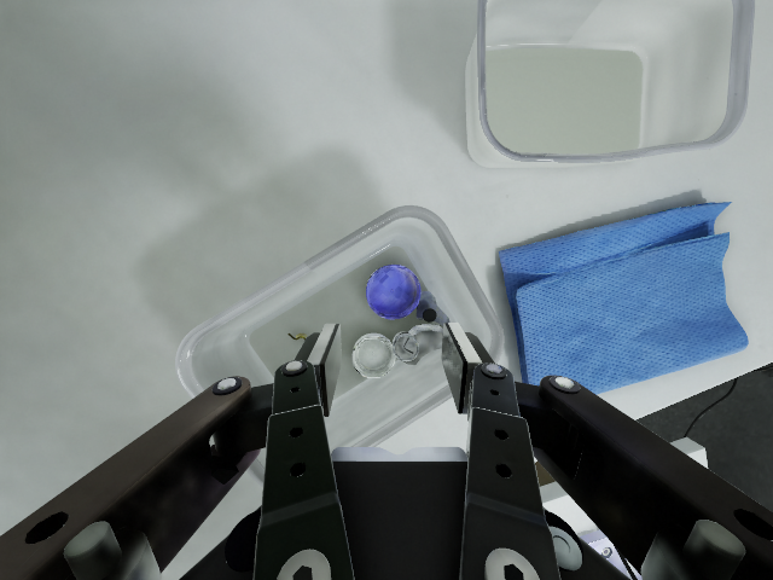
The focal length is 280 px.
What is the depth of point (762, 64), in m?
0.23
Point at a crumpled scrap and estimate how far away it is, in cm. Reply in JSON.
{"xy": [428, 337], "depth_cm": 21.1}
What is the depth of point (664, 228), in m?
0.23
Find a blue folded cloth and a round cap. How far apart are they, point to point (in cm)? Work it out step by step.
Blue folded cloth: at (627, 273), depth ≈ 23.0 cm
Round cap: at (379, 360), depth ≈ 21.8 cm
Difference in the image plane ≈ 21.2 cm
Depth difference = 23.0 - 21.8 = 1.2 cm
Straight-line distance = √(difference in the image plane² + depth difference²) = √(21.2² + 1.2²) = 21.2 cm
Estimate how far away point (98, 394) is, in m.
0.20
